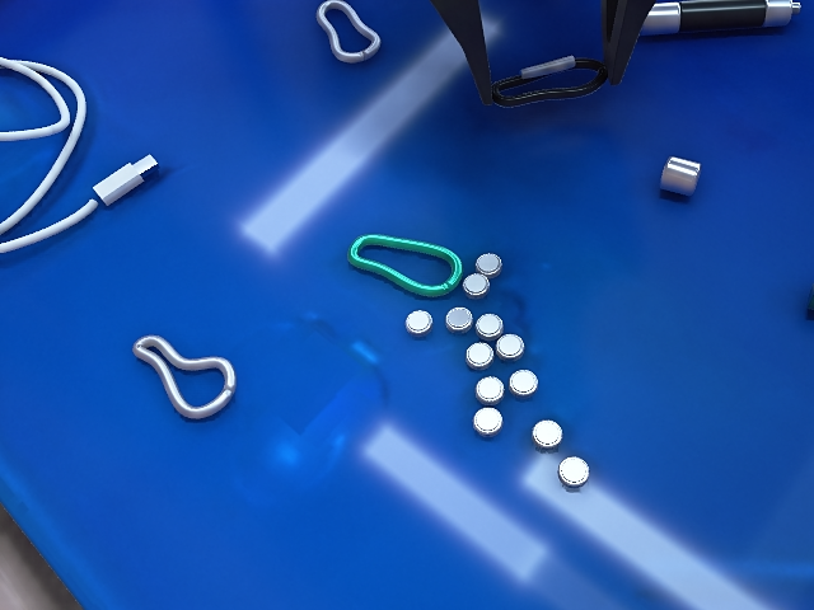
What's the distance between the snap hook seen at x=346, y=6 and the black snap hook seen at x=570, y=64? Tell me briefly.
Straight line: 11.8 centimeters.
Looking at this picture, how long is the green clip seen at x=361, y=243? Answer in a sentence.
I'd guess 4.4 centimeters.
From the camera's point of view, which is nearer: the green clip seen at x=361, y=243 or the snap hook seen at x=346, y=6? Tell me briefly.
Closer: the green clip
